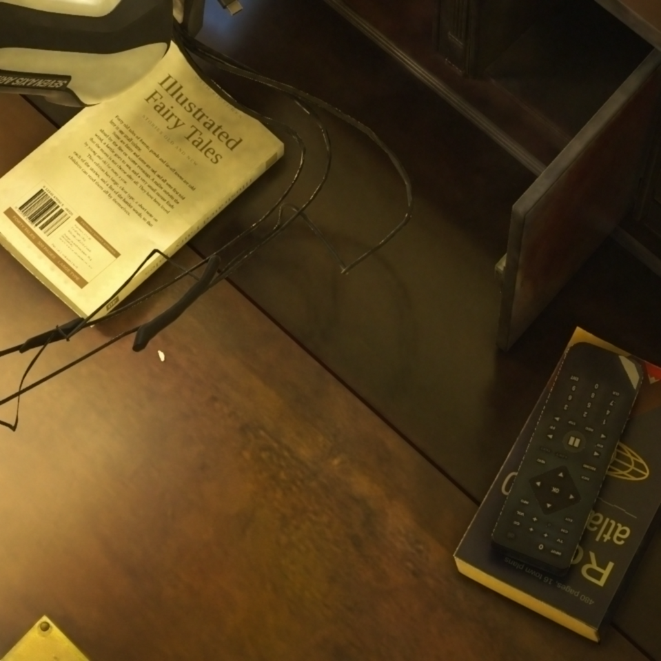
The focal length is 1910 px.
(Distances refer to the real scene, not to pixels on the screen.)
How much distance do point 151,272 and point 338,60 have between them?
228 mm

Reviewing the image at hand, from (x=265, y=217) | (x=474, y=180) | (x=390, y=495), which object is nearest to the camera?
(x=265, y=217)

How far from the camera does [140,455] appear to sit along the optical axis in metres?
1.38

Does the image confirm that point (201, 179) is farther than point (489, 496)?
Yes

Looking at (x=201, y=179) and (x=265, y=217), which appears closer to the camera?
(x=265, y=217)

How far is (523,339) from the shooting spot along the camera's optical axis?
1.38m

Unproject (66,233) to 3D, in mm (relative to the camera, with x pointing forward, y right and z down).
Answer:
(1403, -194, -71)

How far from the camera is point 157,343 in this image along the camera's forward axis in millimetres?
1403

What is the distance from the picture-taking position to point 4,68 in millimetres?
1041

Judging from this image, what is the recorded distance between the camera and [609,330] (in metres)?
1.39

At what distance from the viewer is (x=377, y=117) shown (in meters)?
1.46

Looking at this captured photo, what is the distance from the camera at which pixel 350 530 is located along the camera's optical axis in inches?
52.88

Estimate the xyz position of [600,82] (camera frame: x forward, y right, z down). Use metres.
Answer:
(1.451, 0.205, -0.189)

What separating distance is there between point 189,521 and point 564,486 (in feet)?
0.89

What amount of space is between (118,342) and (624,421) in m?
0.38

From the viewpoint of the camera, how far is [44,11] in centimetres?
104.5

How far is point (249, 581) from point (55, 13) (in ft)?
1.52

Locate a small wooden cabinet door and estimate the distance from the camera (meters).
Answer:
(573, 196), 1.242 meters

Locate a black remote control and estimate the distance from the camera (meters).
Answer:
(595, 394), 1.306 meters
